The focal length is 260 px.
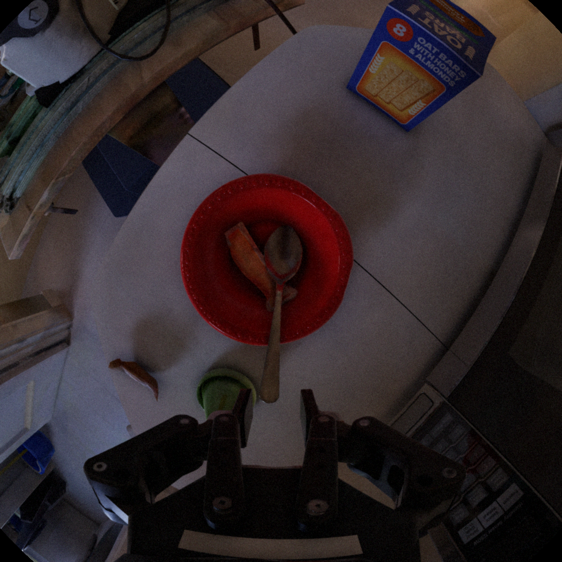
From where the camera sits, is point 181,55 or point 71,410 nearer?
point 181,55

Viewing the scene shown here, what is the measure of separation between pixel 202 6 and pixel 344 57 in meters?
0.20

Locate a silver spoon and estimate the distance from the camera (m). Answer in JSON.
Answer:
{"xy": [281, 270], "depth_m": 0.254}

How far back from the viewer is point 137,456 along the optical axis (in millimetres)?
69

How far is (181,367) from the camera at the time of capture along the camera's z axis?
10.87 inches

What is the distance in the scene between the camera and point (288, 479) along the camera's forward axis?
6.8 centimetres

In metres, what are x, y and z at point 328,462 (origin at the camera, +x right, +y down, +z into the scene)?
(0.016, 0.060, 0.069)

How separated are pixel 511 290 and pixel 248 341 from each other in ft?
0.95

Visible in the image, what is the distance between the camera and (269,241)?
25.2 centimetres

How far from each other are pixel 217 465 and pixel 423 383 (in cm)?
31.3

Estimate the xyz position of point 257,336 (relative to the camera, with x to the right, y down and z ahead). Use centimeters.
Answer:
(-2.1, 4.8, 22.2)

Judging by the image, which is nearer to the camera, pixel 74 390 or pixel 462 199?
pixel 462 199

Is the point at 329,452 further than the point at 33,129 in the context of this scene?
No

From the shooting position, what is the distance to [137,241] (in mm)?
255

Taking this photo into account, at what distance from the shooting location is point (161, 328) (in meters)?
0.27

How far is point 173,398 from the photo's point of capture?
282mm

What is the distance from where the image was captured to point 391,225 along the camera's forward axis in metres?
0.26

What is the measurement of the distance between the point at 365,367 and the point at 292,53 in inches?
15.32

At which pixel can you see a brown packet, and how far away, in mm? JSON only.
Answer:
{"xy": [128, 369], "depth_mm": 249}
